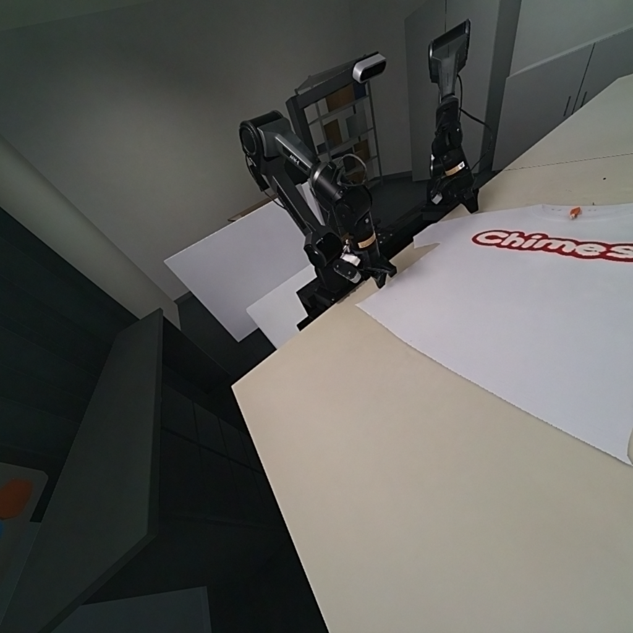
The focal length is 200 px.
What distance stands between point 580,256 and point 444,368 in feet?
1.32

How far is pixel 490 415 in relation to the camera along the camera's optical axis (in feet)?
0.99

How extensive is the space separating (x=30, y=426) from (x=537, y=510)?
1.14m

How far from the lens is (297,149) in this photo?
405mm

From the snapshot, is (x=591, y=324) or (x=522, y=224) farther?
(x=522, y=224)

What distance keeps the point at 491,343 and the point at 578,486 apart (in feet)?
0.67

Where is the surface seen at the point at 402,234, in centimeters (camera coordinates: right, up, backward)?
(35.9, 34.1, -84.5)

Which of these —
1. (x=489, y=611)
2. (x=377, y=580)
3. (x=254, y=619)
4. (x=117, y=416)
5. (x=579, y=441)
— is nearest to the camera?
(x=489, y=611)

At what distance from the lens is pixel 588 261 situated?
0.42 meters

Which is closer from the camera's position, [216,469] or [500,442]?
[500,442]

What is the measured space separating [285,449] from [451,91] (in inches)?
39.16

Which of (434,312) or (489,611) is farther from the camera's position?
(434,312)

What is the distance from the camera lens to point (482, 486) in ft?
0.83

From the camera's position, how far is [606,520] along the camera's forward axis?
208 millimetres

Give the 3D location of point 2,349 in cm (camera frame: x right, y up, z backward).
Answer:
(-101.7, -10.7, -65.7)

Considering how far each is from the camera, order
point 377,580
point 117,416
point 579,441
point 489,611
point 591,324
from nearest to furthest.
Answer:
1. point 489,611
2. point 377,580
3. point 579,441
4. point 591,324
5. point 117,416

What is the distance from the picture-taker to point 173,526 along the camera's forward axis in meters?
0.47

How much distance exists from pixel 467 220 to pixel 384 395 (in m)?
0.70

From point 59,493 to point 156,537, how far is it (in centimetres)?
27.9

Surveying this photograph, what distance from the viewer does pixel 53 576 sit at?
36.5cm

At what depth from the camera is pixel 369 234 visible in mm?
450

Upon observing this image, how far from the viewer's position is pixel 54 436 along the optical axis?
24.55 inches

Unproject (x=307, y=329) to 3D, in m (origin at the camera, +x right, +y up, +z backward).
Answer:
(-0.026, -0.038, -0.588)
